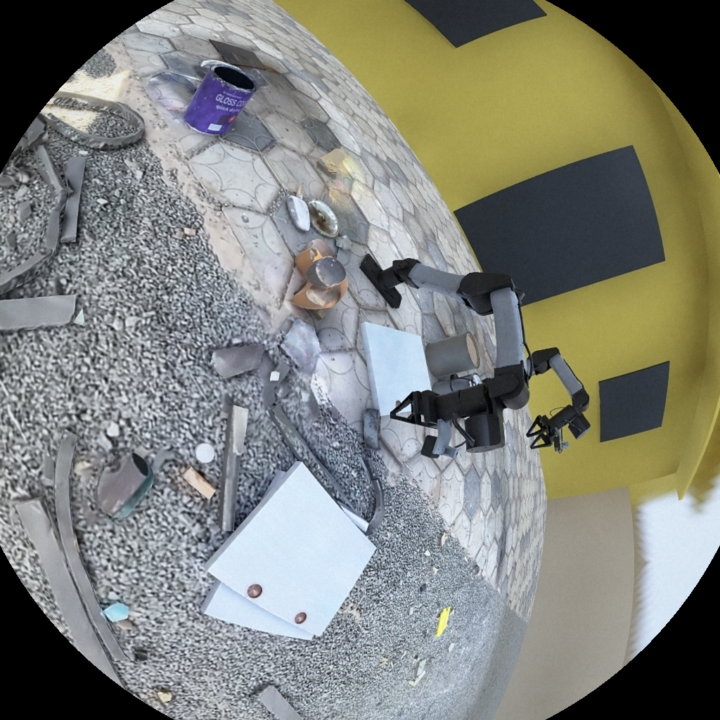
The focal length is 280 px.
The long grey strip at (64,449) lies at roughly 20 centimetres from the camera.
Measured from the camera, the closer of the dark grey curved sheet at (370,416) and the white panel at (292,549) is the white panel.
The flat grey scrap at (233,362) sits 44 centimetres from the camera.
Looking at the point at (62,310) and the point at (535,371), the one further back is the point at (535,371).
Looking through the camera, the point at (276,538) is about 38 centimetres away.
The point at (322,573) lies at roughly 42 centimetres from the camera.
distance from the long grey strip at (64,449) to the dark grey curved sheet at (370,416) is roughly 63 centimetres
